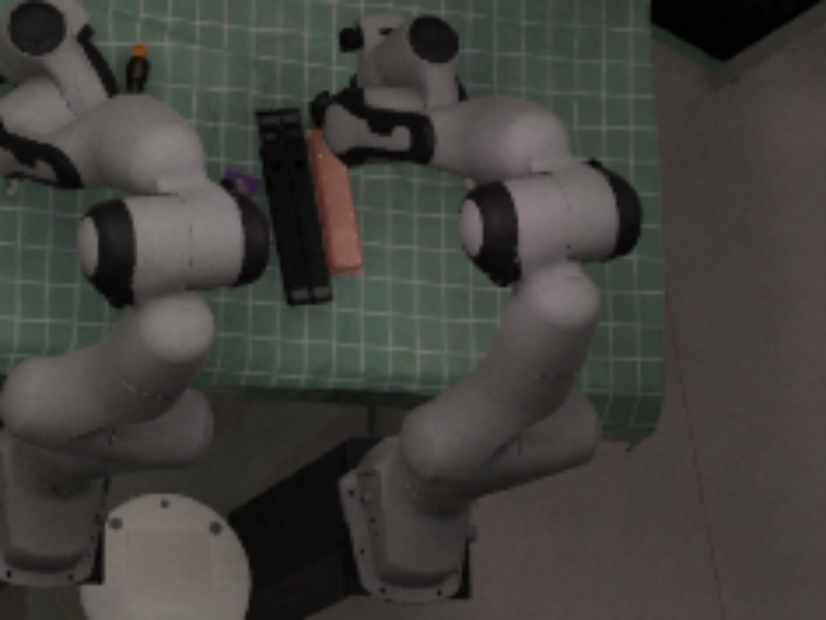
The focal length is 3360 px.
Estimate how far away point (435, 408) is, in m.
4.065
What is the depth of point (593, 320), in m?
3.899
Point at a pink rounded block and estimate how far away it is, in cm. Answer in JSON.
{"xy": [348, 239], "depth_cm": 448.4}
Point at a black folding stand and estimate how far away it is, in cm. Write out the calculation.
Location: (306, 274)
Opposite edges: (275, 112), (310, 303)
Size in pixels = √((310 − 275)² + (303 − 112)²) = 194 px
Physical size ≈ 26.4 cm
Depth = focal length × physical size ÷ size in pixels = 3360 × 26.4 ÷ 194 = 457.2 cm
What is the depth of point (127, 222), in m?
3.672
